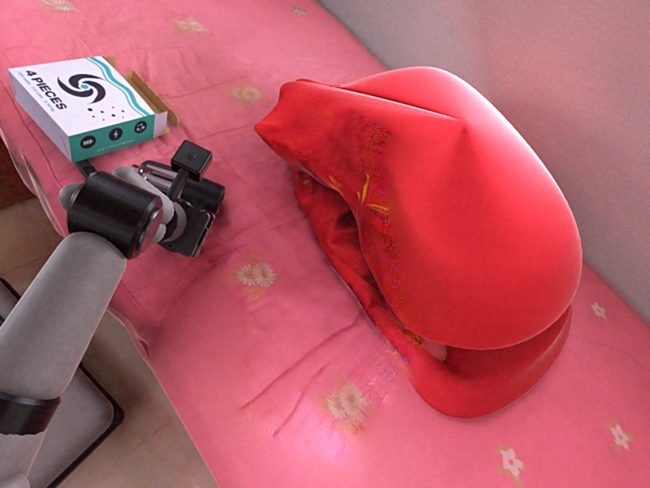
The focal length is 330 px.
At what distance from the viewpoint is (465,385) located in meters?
0.583

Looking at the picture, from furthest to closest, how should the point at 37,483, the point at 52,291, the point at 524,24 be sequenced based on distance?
the point at 524,24, the point at 37,483, the point at 52,291

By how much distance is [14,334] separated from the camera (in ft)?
0.654

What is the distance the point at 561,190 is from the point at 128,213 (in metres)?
1.050

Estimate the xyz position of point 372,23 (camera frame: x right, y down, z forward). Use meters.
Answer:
(0.133, -0.696, 1.100)

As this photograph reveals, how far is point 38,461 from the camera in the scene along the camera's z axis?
534mm

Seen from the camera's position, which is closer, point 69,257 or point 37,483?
point 69,257

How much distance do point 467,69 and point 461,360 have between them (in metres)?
0.787

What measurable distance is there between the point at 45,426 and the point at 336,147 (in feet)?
1.584

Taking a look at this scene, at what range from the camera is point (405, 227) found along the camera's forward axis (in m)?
0.539

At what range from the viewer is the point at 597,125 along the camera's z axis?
34.09 inches

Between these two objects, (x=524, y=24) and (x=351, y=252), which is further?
(x=524, y=24)

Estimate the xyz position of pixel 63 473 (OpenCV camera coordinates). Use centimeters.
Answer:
(-54.7, 47.8, 60.3)

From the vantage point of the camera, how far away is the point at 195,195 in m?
0.532

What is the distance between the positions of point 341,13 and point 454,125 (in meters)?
0.838

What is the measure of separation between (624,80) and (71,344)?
1079 millimetres

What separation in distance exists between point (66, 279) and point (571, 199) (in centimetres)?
110.7

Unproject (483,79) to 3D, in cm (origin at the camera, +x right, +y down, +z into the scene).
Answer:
(40.7, -43.8, 97.0)

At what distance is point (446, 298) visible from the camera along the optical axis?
534 mm

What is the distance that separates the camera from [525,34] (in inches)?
34.44

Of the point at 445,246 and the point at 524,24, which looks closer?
the point at 445,246

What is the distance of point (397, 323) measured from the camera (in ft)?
2.050

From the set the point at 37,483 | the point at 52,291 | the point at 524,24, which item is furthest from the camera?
the point at 524,24
